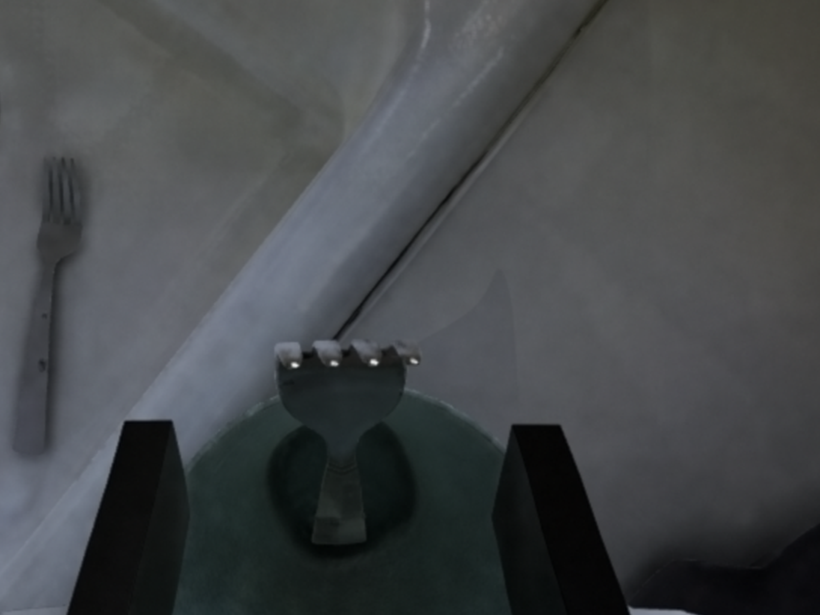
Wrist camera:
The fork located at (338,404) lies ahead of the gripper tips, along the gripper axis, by 3.7 cm.
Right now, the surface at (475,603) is 10.6 cm from the gripper tips.
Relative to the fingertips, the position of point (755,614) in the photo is lower.
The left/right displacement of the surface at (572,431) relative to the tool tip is 9.3 cm right.
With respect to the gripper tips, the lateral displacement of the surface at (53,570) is 10.2 cm left.
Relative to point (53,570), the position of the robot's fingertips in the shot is higher.
